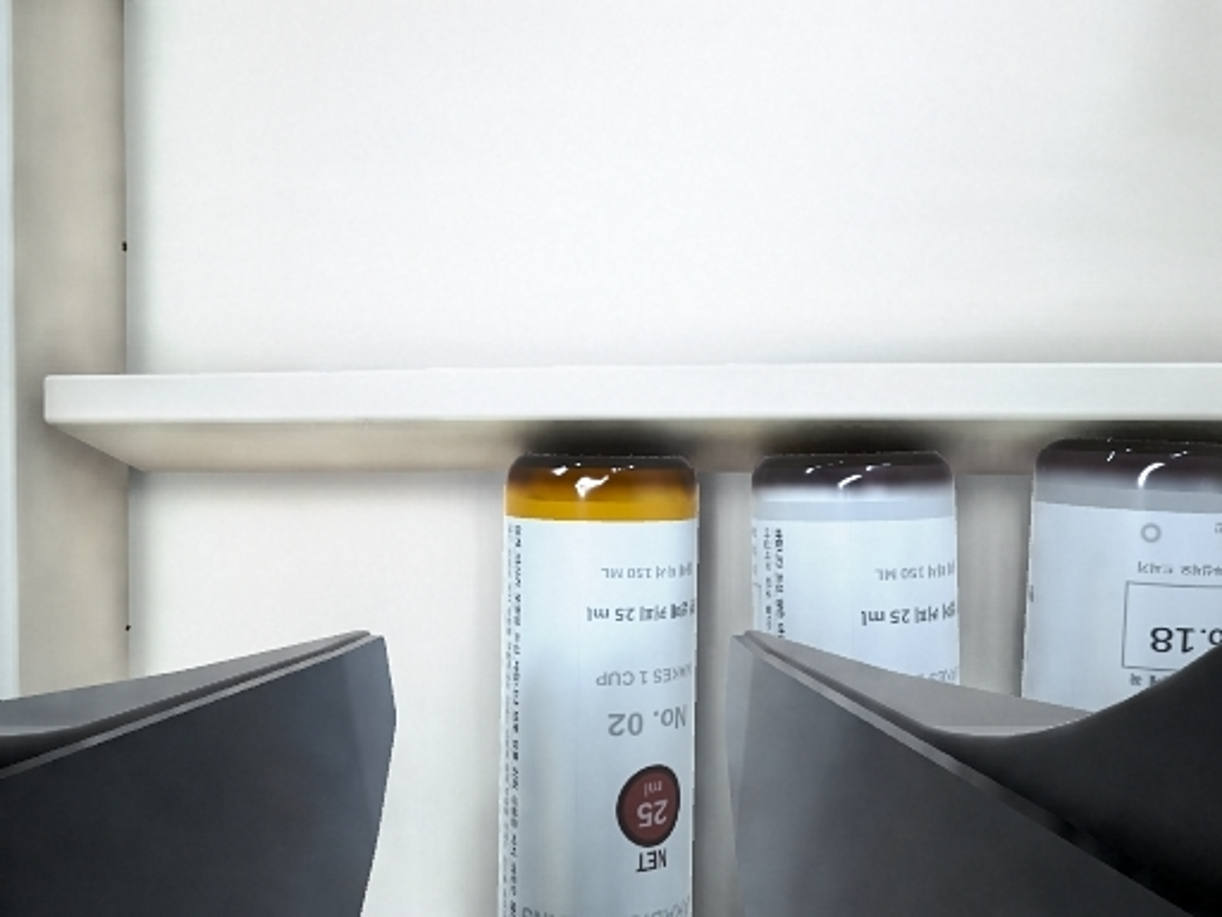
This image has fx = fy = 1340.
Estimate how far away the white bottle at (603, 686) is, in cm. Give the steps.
Actual size ≈ 2.3 cm
Opposite edges: (501, 684), (694, 688)
Size in the image = √((694 − 501)² + (688 − 684)²) = 193 px
Distance = focal length × actual size ÷ size in the image = 1340 × 2.3 ÷ 193 = 16.0 cm
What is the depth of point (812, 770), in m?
0.078
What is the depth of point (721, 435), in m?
0.158
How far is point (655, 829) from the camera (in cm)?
15.6
